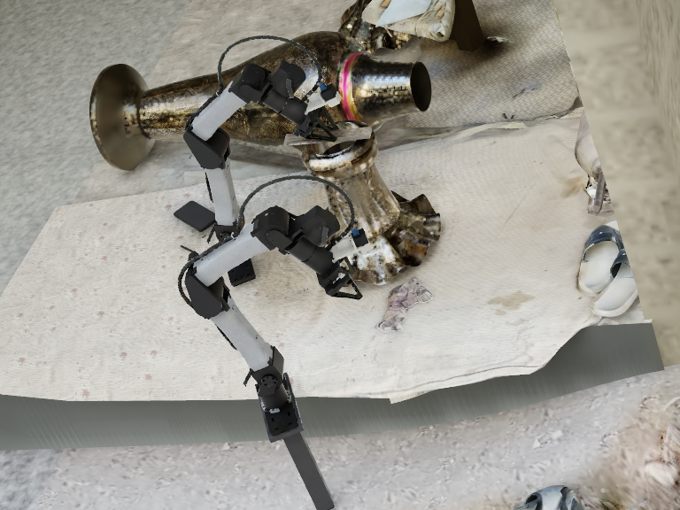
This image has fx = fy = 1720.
Input: Find the depth of the crumpled rag cloth at column 405, row 298.
A) 2.65 m B) 4.26 m
Output: B
Input: Tell me the distance between the crumpled rag cloth at column 405, row 298 and the large engraved brass vase at column 161, row 117.
A) 0.24 m B) 1.11 m C) 0.51 m D) 0.11 m
Output: B
Input: please estimate depth for the surface at column 155, row 288
A) 1.55 m B) 2.68 m C) 4.64 m D) 0.89 m
Output: C
